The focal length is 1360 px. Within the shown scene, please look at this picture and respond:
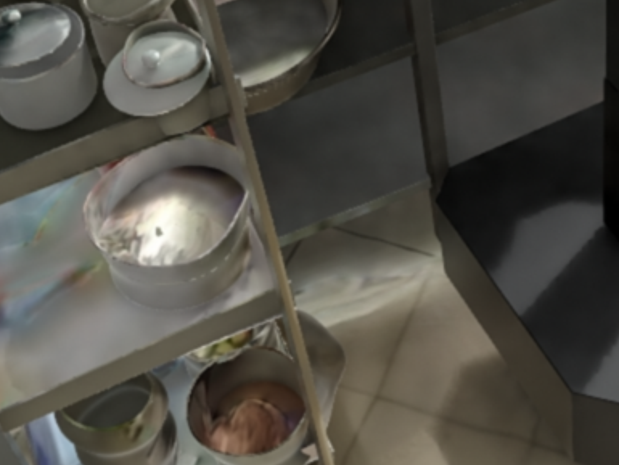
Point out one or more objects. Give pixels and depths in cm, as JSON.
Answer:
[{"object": "steel pot", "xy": [95, 219], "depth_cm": 170.3}]

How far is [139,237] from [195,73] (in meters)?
0.405

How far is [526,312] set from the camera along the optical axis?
2296mm

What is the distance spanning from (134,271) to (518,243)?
0.958 meters

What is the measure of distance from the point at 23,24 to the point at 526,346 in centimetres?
121.2

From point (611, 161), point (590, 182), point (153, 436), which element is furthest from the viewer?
point (590, 182)

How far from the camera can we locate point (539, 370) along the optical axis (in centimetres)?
230.3

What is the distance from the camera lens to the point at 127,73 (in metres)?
1.364

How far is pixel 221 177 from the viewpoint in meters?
1.735

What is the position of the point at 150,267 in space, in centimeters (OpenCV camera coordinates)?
(-18.8, 4.2, 161.2)

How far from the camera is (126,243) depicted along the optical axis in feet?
5.589

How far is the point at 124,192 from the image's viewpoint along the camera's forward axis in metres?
1.752

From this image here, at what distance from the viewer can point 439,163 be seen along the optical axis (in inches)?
101.25

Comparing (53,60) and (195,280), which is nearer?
(53,60)

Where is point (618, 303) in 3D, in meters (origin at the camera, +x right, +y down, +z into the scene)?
(0.517, 0.118, 2.279)

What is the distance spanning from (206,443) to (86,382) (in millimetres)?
335

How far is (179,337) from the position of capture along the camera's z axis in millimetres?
1624

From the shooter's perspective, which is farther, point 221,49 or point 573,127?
point 573,127
